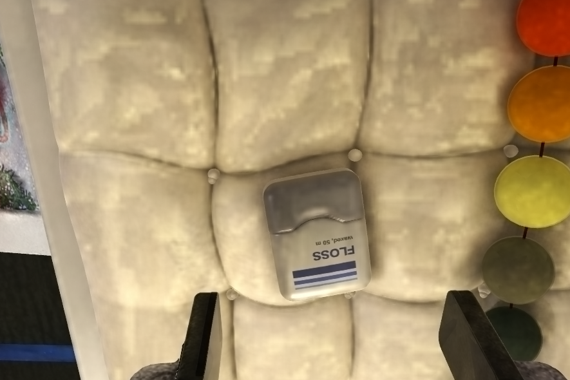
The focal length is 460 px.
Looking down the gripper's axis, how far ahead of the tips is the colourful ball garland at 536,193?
about 3.9 cm

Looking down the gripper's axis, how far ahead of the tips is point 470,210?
about 5.3 cm

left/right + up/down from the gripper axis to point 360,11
right: 1.5 cm, up: 8.0 cm

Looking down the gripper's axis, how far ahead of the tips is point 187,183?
about 7.0 cm

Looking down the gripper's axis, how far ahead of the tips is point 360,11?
about 7.4 cm

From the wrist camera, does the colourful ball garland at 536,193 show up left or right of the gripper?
right

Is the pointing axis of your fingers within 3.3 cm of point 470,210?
no

